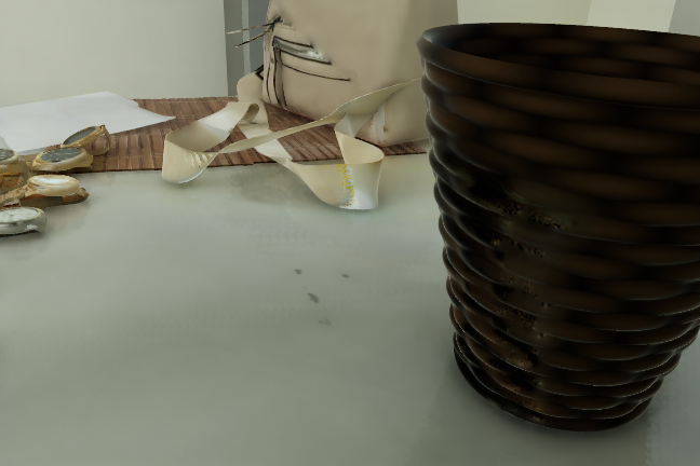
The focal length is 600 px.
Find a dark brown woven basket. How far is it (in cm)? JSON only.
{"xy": [564, 179], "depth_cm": 22.1}
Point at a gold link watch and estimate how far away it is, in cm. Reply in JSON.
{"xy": [70, 161], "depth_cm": 57.5}
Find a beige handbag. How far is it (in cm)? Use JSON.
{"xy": [334, 62], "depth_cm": 71.4}
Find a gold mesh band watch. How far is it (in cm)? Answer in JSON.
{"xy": [86, 136], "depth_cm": 61.4}
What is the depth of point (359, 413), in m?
0.304
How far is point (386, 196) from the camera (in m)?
0.575
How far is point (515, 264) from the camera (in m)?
0.253
